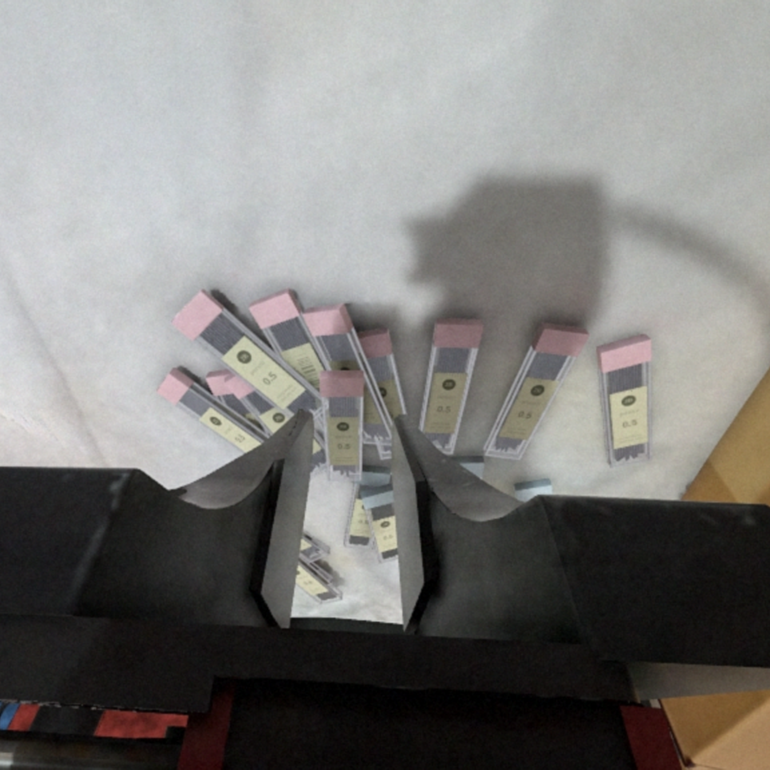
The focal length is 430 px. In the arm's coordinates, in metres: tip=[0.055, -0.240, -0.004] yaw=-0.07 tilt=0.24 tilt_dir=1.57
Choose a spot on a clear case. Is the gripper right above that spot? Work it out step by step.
Clear case: at (451, 357)
Going straight down, the gripper lands at: (354, 352)
Gap right in the image ≈ 0.040 m
Gap up in the image ≈ -0.005 m
Image right, in the arm's axes = (cos(yaw), sin(yaw)) = (cos(-0.07), sin(-0.07)) = (0.998, -0.070)
Image up, in the arm's axes = (-sin(yaw), cos(yaw)) = (0.070, 0.998)
Move = gap right × image right + gap up × image up = 0.040 × (0.998, -0.070) + (-0.005) × (0.070, 0.998) = (0.040, -0.008) m
New position = tip + move = (0.055, -0.240) + (0.040, -0.008) = (0.095, -0.248) m
Distance to move = √(0.040² + (-0.008)²) = 0.041 m
Lined up (within 0.02 m)? 0.041 ≥ 0.02, so no
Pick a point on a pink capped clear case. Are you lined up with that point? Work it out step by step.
Pink capped clear case: at (288, 318)
Going straight down, the gripper lands at: (354, 352)
Gap right in the image ≈ -0.027 m
Gap up in the image ≈ 0.010 m
Image right, in the arm's axes = (cos(yaw), sin(yaw)) = (cos(-0.07), sin(-0.07)) = (0.998, -0.070)
Image up, in the arm's axes = (-sin(yaw), cos(yaw)) = (0.070, 0.998)
Move = gap right × image right + gap up × image up = -0.027 × (0.998, -0.070) + 0.010 × (0.070, 0.998) = (-0.026, 0.012) m
New position = tip + move = (0.055, -0.240) + (-0.026, 0.012) = (0.029, -0.228) m
Distance to move = √((-0.026)² + 0.012²) = 0.029 m
Lined up (within 0.02 m)? 0.029 ≥ 0.02, so no
